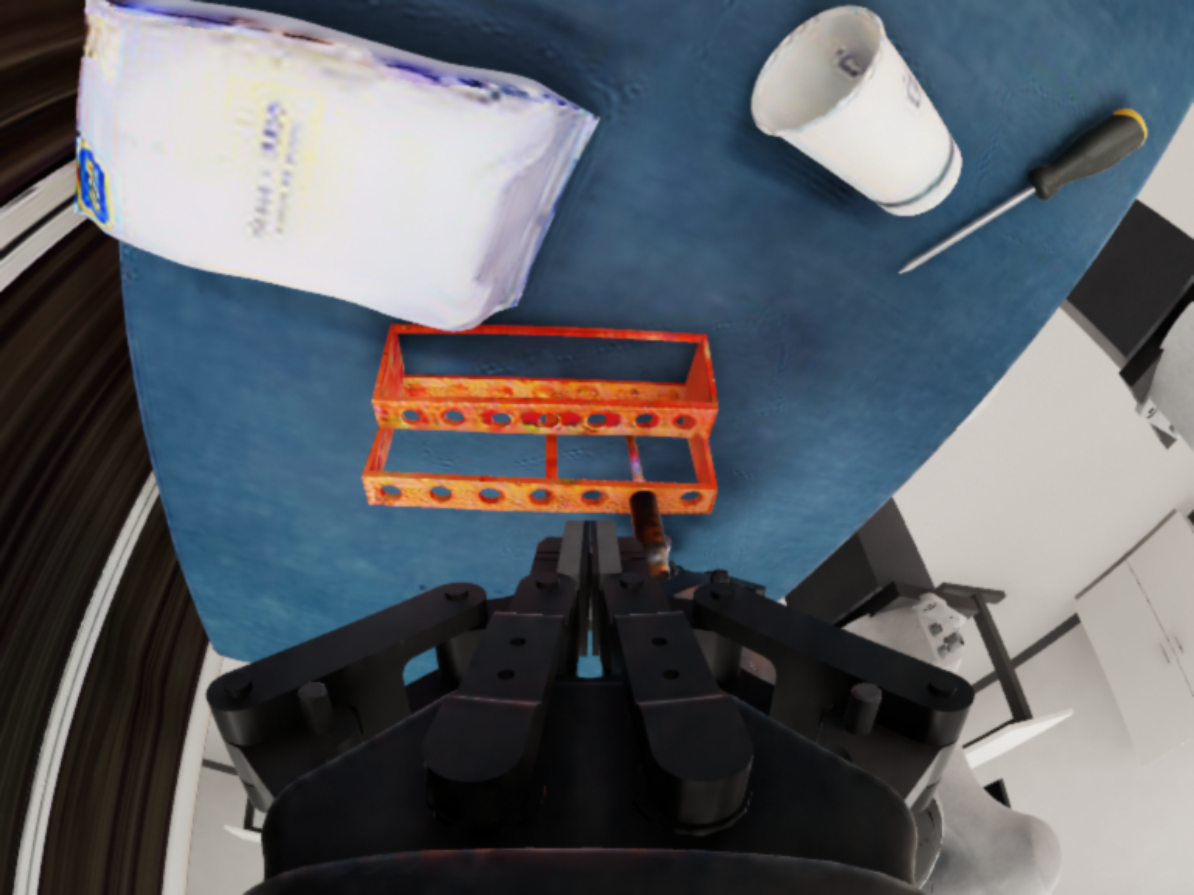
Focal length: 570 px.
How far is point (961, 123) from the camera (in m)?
0.231
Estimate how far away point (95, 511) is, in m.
0.487
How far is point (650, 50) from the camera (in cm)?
21.3
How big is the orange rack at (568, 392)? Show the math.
True span ≈ 17.8 cm
Edge pixels: (376, 414), (713, 423)
Span in pixels = √((713 - 376)² + (423 - 414)²) = 337 px
